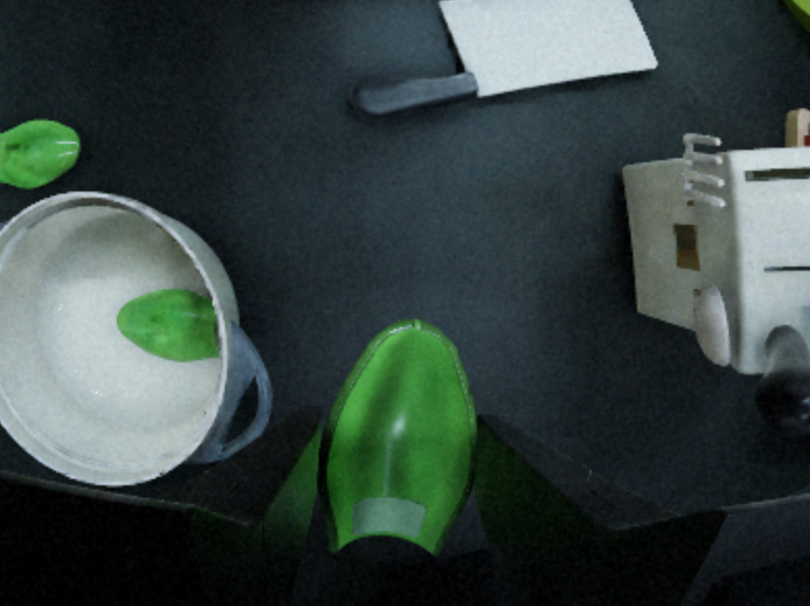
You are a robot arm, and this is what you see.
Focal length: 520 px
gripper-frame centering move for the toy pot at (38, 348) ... 16 cm to the left, then 2 cm down
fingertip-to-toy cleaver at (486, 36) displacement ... 5 cm to the right, then 12 cm up, then 14 cm forward
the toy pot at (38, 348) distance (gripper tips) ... 19 cm
